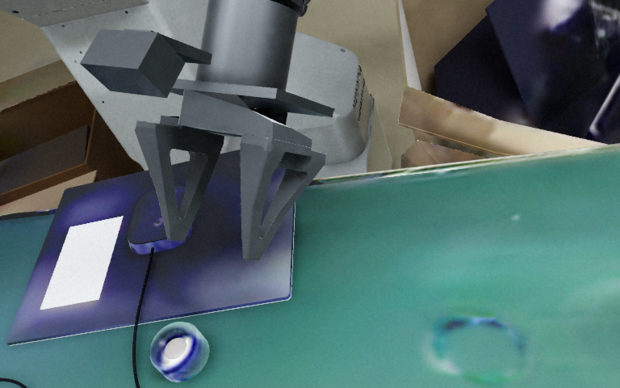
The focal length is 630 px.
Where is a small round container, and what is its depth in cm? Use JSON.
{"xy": [178, 345], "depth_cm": 41.6}
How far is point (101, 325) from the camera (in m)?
0.472
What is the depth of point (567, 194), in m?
0.429
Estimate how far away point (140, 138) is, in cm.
39.8
